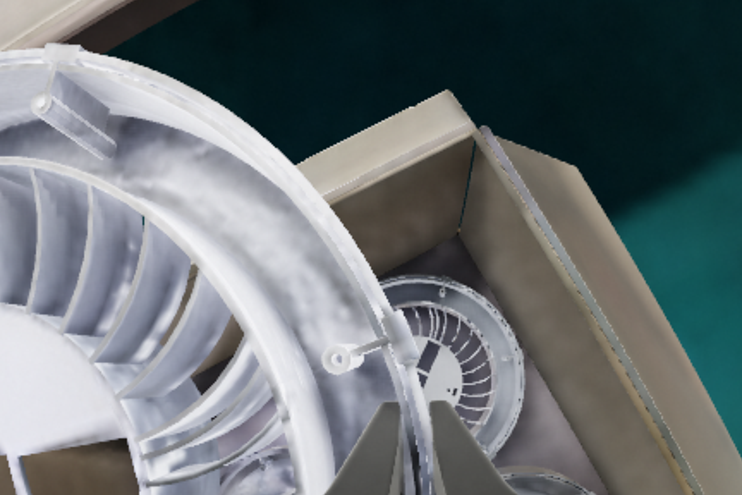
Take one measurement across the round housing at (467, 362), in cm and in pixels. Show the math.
True size ≈ 13.9 cm
Edges: (434, 275), (500, 448)
Size in pixels = √((500 - 434)² + (448 - 275)²) = 185 px
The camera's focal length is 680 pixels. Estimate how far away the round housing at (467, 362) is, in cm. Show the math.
Depth = focal length · true size / size in pixels = 680 · 13.9 / 185 = 51.1 cm
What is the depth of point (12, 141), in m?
0.13
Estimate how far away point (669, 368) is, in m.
0.36
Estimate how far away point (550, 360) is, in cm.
45.2
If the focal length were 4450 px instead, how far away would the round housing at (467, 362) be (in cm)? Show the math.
Depth = focal length · true size / size in pixels = 4450 · 13.9 / 185 = 334.4 cm
